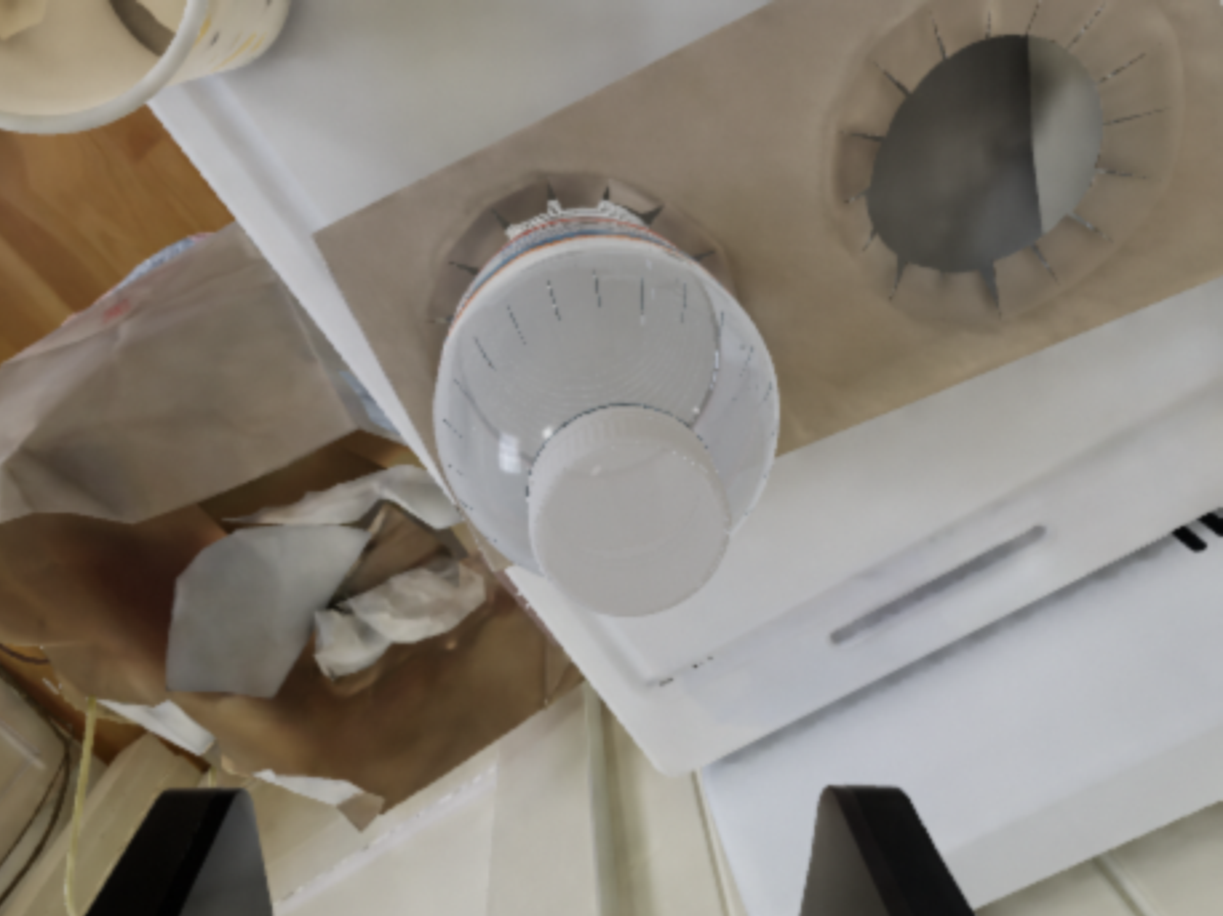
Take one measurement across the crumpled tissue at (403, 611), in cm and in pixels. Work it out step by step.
True span ≈ 13.3 cm
Endpoints: (315, 653), (480, 576)
Apparent span = sqrt((480 - 315)^2 + (653 - 576)^2) = 182 px
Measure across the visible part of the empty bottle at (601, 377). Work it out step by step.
True span ≈ 5.8 cm
Endpoints: (433, 414), (763, 343)
Apparent span = sqrt((763 - 433)^2 + (414 - 343)^2) = 338 px
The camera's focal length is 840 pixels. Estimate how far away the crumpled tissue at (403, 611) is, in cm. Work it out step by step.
Distance from the camera = focal length * true span / apparent span = 840 * 13.3 / 182 = 61.4 cm
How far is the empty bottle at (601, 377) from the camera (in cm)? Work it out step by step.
Distance from the camera = focal length * true span / apparent span = 840 * 5.8 / 338 = 14.4 cm
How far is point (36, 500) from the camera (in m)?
0.396
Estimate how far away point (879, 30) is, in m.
0.195
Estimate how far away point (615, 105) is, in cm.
20.3
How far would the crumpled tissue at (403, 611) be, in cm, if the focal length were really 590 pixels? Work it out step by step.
Distance from the camera = focal length * true span / apparent span = 590 * 13.3 / 182 = 43.1 cm
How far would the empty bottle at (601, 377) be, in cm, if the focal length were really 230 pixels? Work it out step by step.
Distance from the camera = focal length * true span / apparent span = 230 * 5.8 / 338 = 3.9 cm
